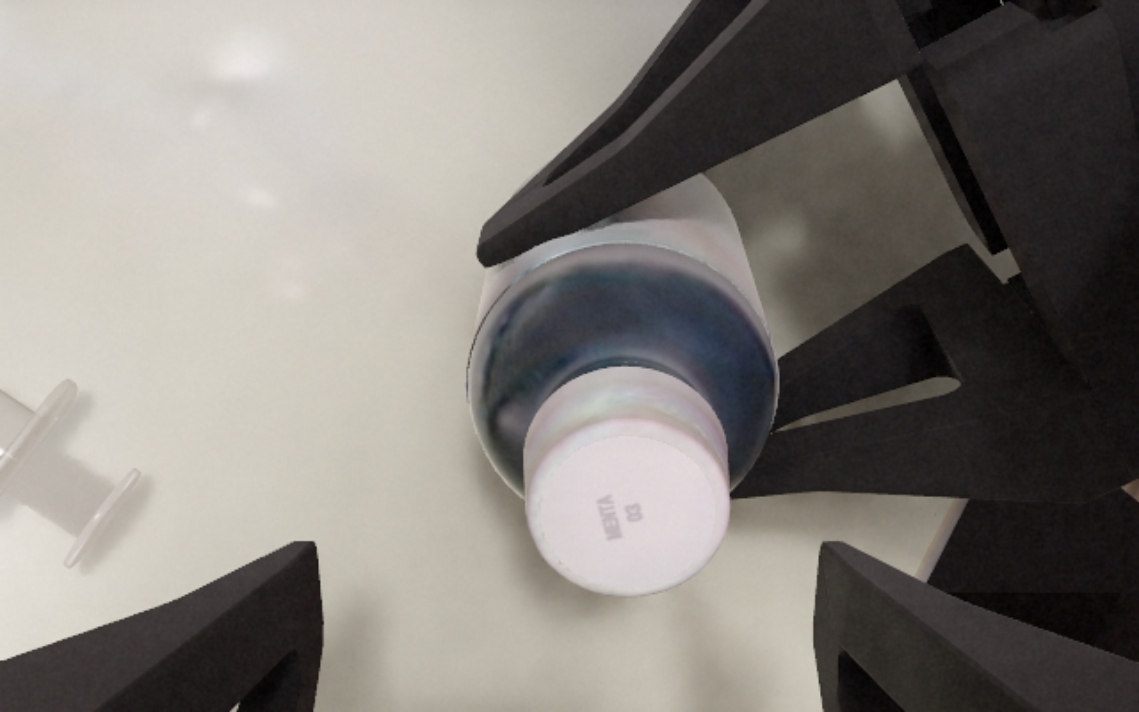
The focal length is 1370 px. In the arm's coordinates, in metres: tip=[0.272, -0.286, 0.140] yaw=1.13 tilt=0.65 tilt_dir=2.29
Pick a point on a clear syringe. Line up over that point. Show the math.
Clear syringe: pixel (54, 485)
Spot straight below the gripper: (399, 589)
Offset right in the image ≈ -0.067 m
Offset up in the image ≈ 0.019 m
Image right, in the arm's axes = (cos(yaw), sin(yaw)) = (cos(1.13), sin(1.13)) = (0.427, 0.904)
Image up, in the arm's axes = (-sin(yaw), cos(yaw)) = (-0.904, 0.427)
Move = offset right * image right + offset up * image up = -0.067 * (0.427, 0.904) + 0.019 * (-0.904, 0.427) = (-0.046, -0.052) m
Goal = tip + move = (0.272, -0.286) + (-0.046, -0.052) = (0.226, -0.338) m
Distance to move = sqrt((-0.046)^2 + (-0.052)^2) = 0.069 m
Lined up before moving (within 0.02 m)? 0.069 >= 0.02, so no
